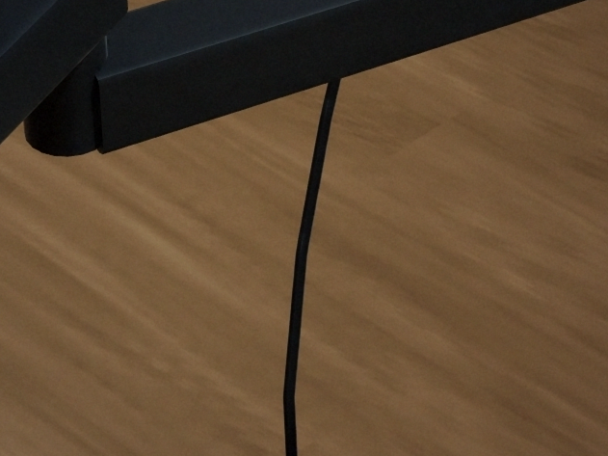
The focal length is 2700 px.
Prompt: Estimate how far from the lens the spot at pixel x=251, y=102 is.
Response: Around 24.3 inches.

Prompt: Looking at this photo, what's the depth of the spot at pixel x=42, y=63?
Response: About 22.3 inches from the camera.

Prompt: how far away is the spot at pixel x=206, y=84 from the camera in this shot
Response: Its depth is about 23.9 inches.

Prompt: how far apart the spot at pixel x=42, y=63 and the spot at pixel x=25, y=112
Response: Somewhere around 0.4 inches.

Prompt: Is the spot at pixel x=25, y=112 in excess of 30 inches from the lens? Write 1 for yes and 0 for no.
Response: 0

Prompt: i need the depth for the spot at pixel x=226, y=93
Response: The depth is 24.1 inches.

Prompt: Estimate depth: the spot at pixel x=61, y=147.
Response: It's roughly 23.7 inches from the lens.

